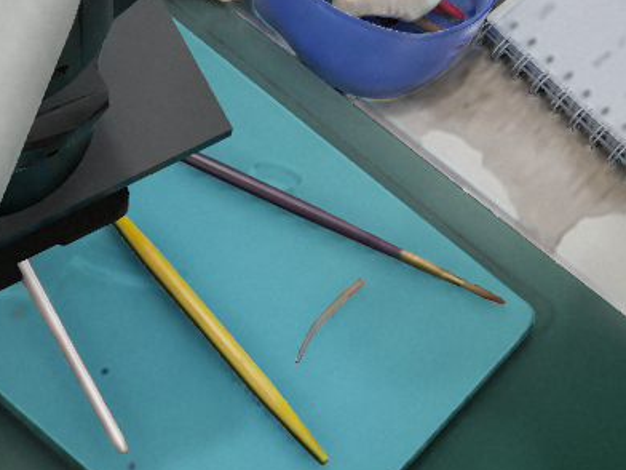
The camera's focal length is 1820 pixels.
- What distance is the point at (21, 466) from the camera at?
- 53.0 centimeters
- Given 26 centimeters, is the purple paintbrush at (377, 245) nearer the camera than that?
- no
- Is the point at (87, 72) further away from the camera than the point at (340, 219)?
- no
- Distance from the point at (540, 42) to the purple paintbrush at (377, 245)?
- 10.2 centimeters
